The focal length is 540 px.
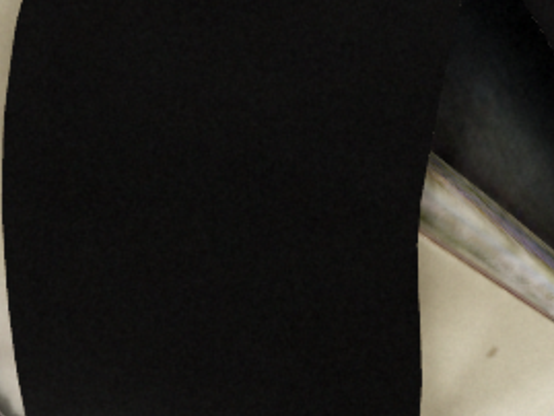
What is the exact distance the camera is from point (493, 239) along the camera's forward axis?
0.074 m

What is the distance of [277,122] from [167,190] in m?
0.013

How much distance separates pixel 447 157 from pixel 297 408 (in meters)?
0.049

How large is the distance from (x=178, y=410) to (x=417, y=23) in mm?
52

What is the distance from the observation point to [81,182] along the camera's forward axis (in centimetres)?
5.3

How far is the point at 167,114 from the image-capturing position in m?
0.051

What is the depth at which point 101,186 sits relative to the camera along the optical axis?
5.3cm

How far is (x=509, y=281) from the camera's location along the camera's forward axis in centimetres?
8.0

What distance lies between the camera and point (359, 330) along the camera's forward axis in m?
0.065

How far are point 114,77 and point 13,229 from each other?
0.065 feet

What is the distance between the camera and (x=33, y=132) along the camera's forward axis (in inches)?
1.96

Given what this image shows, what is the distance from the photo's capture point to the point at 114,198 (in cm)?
5.4

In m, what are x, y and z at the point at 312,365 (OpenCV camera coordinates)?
(0.005, 0.020, 0.065)

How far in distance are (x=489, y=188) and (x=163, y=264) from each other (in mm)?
63

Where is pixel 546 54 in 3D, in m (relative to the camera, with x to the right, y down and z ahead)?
(0.046, -0.024, 0.080)

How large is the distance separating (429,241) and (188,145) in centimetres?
3.5

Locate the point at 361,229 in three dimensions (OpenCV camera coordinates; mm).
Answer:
(10, 3, 62)

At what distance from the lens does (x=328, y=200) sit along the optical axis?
0.195ft
